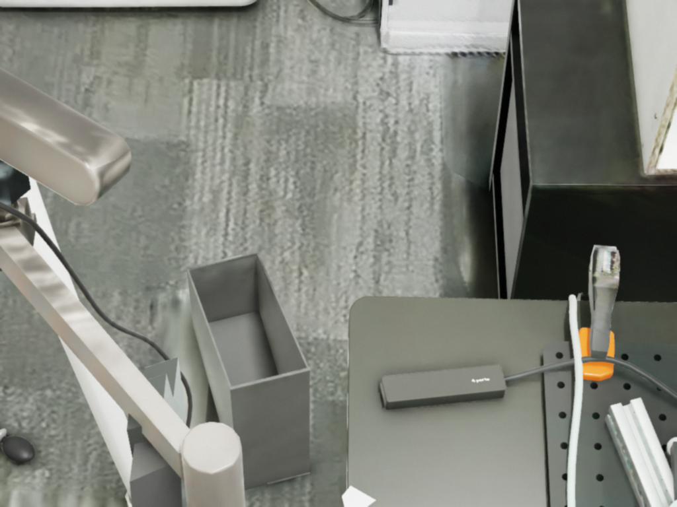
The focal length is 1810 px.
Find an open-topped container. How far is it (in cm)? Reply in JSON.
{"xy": [224, 309], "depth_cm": 241.4}
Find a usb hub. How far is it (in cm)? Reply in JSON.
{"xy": [449, 384], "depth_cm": 138.6}
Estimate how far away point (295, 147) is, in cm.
257.8
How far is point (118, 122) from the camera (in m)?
2.595
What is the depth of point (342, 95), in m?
2.624
